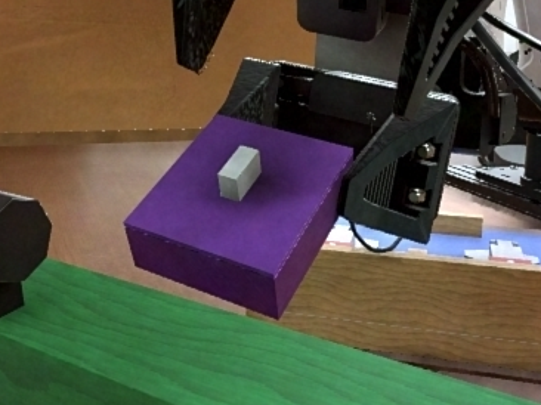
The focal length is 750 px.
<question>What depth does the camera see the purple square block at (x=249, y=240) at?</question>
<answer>About 26.2 centimetres.</answer>
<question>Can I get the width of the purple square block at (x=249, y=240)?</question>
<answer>About 6.7 centimetres.</answer>
